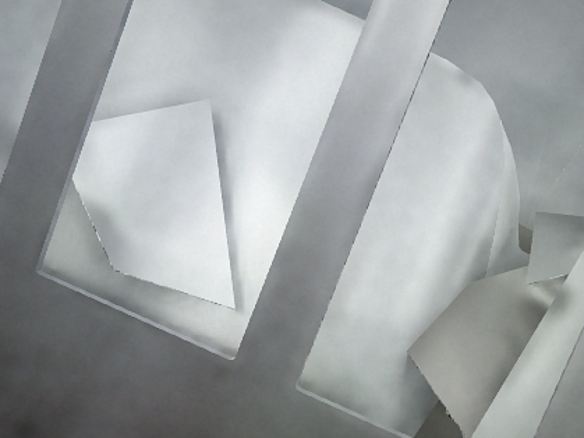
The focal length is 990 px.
What's the camera's distance to the white polygonal slab at (176, 184)? 0.189m
Tell me the distance between the white polygonal slab at (176, 184) and the spot at pixel (467, 49). 0.122m
What's the camera's distance to the spot at pixel (431, 183)? 0.194m
Give me the range from the camera to the spot at pixel (545, 317). 0.193m
From the camera's point of view, which is nearer: the spot at pixel (77, 186) or the spot at pixel (39, 343)? the spot at pixel (39, 343)
Which is nearer to us in this shot, the spot at pixel (305, 431) or the spot at pixel (431, 222)? the spot at pixel (305, 431)
The spot at pixel (467, 49) is how far from the camera? 0.279m
